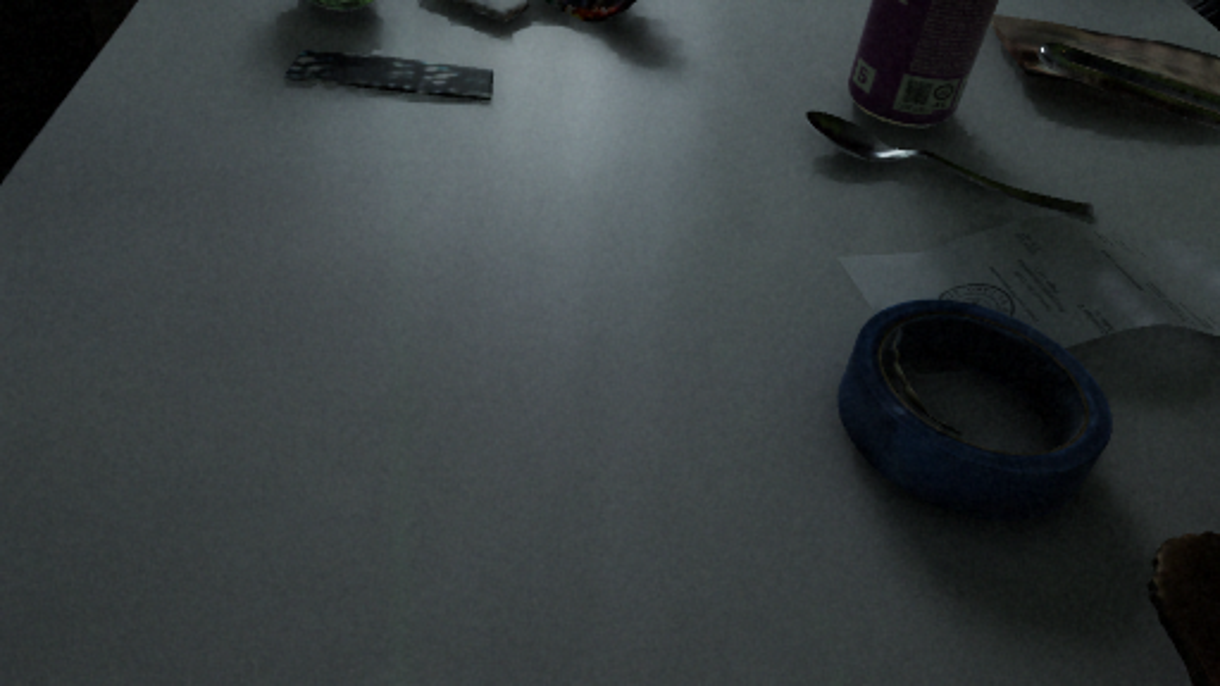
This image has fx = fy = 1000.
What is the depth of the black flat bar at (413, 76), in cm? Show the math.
True span ≈ 10.9 cm
Edge pixels: (293, 63), (492, 85)
Span in pixels = √((492 − 293)² + (85 − 63)²) = 200 px
Depth = focal length × true span ÷ span in pixels = 1000 × 10.9 ÷ 200 = 54.5 cm
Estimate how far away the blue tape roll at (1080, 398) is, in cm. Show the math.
True span ≈ 9.0 cm
Edge pixels: (853, 351), (1090, 470)
Span in pixels = √((1090 − 853)² + (470 − 351)²) = 265 px
Depth = focal length × true span ÷ span in pixels = 1000 × 9.0 ÷ 265 = 34.0 cm
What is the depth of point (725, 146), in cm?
53.7
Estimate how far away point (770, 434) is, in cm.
37.3
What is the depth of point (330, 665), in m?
0.28
